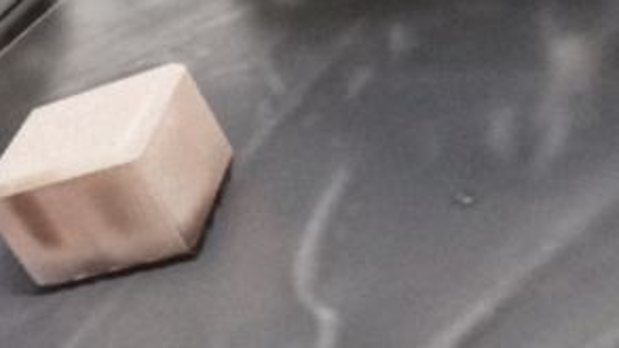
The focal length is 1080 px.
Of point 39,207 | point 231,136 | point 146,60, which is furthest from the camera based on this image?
point 146,60

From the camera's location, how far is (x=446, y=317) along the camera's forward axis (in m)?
0.161

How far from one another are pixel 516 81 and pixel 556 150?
0.029 meters

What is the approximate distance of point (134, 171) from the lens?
196mm

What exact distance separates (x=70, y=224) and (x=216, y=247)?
0.028 m

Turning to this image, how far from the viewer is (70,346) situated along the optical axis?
20.0 cm

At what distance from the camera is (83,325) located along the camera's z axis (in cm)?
20.4

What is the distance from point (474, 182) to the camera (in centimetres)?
18.7

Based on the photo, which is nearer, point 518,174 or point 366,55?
point 518,174

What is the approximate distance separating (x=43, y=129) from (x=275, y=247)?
0.059 meters

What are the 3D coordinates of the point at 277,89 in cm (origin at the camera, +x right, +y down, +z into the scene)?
(-0.7, -2.0, 25.3)

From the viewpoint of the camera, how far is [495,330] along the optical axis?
154mm

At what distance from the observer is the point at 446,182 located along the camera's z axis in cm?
19.0

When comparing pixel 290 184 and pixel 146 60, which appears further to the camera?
pixel 146 60

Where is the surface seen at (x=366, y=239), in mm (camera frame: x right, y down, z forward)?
(10, 11, 187)

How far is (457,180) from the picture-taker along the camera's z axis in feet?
0.622

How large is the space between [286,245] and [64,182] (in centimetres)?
4.3
